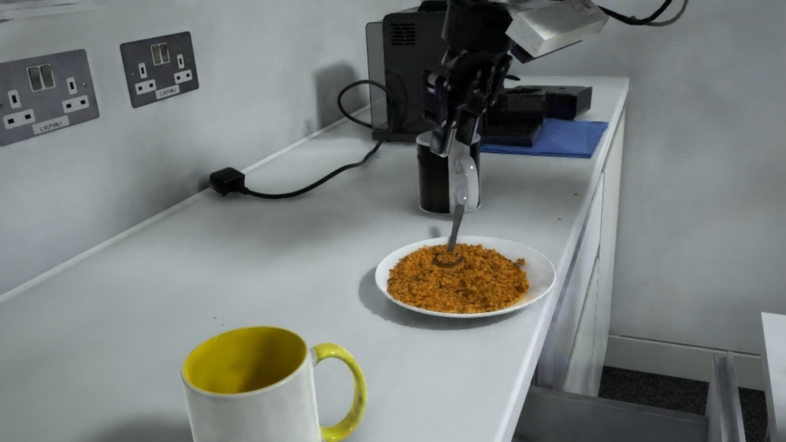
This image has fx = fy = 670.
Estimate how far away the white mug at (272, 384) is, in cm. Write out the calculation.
Physical size: about 12.5 cm
Edge pixels: (182, 384), (365, 384)
Apparent size = 365 - 182 = 183 px
Depth = focal length * physical size / apparent size = 670 * 12.5 / 183 = 45.8 cm
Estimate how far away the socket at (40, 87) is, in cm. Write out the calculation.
Physical size: about 8.6 cm
Edge pixels: (34, 56), (50, 131)
Apparent size = sqrt((50 - 34)^2 + (131 - 56)^2) = 77 px
Depth = focal length * physical size / apparent size = 670 * 8.6 / 77 = 74.8 cm
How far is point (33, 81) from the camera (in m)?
0.754
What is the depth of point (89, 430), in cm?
51.9
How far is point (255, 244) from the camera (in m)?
0.851
